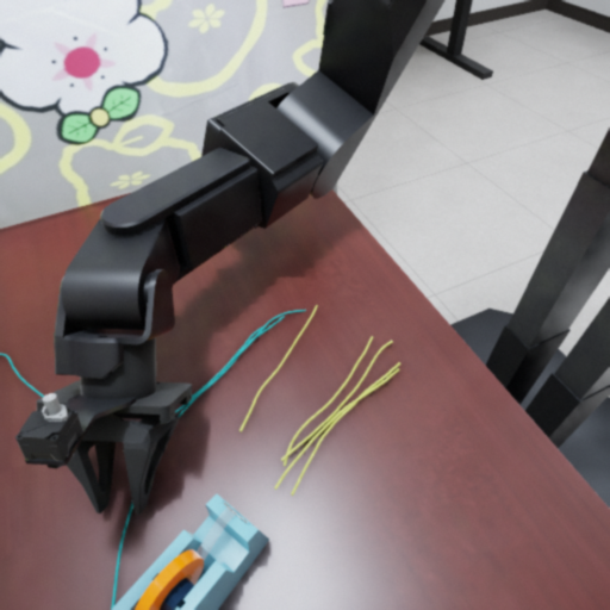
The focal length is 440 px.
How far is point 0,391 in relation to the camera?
0.465m

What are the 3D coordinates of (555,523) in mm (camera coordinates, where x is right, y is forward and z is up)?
(205, 362, -179)

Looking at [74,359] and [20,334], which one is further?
[20,334]

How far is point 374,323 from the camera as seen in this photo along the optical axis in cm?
50.4

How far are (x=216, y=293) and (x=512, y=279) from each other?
130.0 centimetres

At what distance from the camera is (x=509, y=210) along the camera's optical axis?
1786 millimetres

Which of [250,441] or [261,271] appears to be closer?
[250,441]

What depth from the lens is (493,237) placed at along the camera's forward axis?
5.522 ft

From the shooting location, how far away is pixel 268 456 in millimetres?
408

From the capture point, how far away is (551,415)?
0.646 meters

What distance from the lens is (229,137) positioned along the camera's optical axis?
0.436 m

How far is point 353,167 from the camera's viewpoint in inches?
79.97

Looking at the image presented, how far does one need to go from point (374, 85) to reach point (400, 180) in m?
1.558

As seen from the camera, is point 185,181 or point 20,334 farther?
point 20,334

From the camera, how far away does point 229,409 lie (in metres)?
0.441

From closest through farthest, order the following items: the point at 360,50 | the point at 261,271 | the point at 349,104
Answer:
the point at 360,50
the point at 349,104
the point at 261,271

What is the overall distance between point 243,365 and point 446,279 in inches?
48.23

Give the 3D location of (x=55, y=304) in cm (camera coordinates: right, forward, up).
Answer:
(-30.6, 54.3, 0.1)

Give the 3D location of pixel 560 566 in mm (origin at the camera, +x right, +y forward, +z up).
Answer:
(198, 343, -202)

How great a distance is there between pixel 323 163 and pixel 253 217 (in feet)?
0.343

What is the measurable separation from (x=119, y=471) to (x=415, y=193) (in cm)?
172.7

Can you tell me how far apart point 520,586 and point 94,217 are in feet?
2.183

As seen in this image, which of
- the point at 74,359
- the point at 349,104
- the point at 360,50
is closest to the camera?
the point at 74,359
